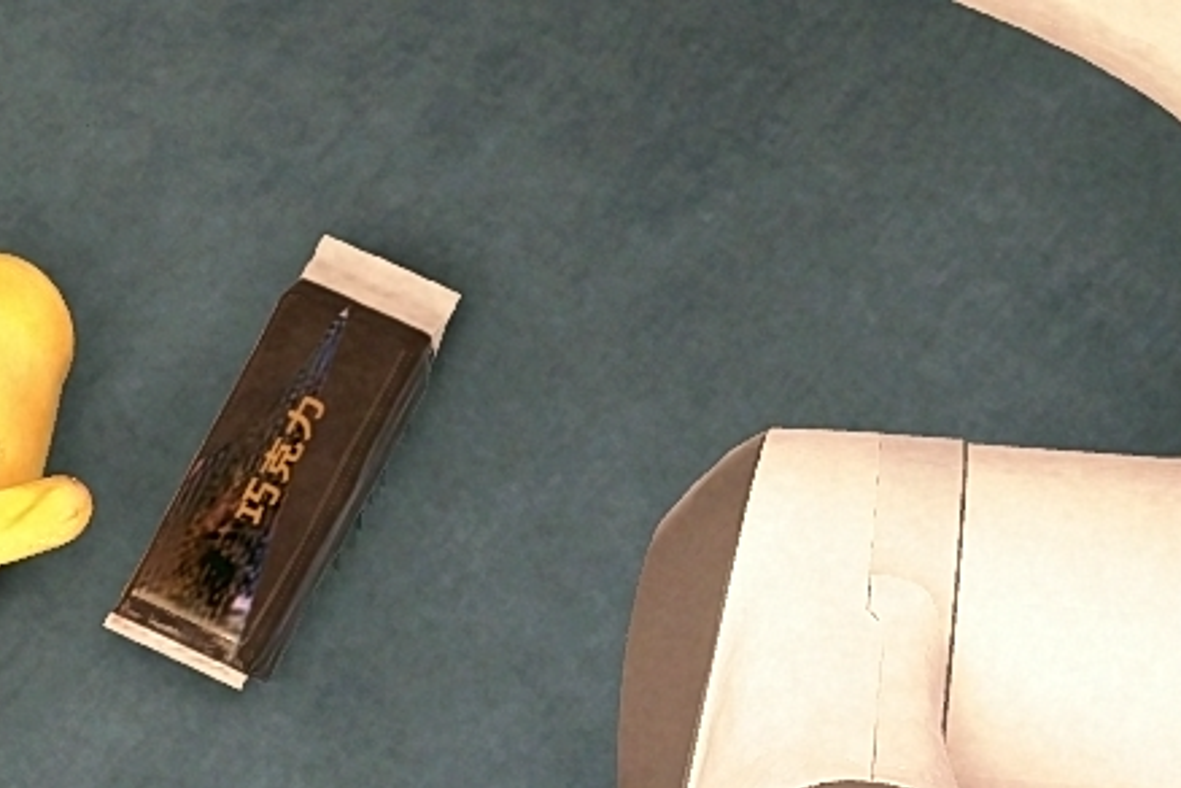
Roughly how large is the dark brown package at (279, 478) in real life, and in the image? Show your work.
True size ≈ 14.2 cm
Opposite edges: (182, 660), (395, 264)
Apparent size = √((395 - 182)² + (660 - 264)²) = 450 px
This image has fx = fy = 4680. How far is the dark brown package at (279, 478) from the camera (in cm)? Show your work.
Depth = focal length · true size / apparent size = 4680 · 14.2 / 450 = 147.7 cm
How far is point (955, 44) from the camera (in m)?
1.447
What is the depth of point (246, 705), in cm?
140.0
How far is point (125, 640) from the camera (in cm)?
141.0
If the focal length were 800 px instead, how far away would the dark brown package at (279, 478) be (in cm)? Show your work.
Depth = focal length · true size / apparent size = 800 · 14.2 / 450 = 25.2 cm
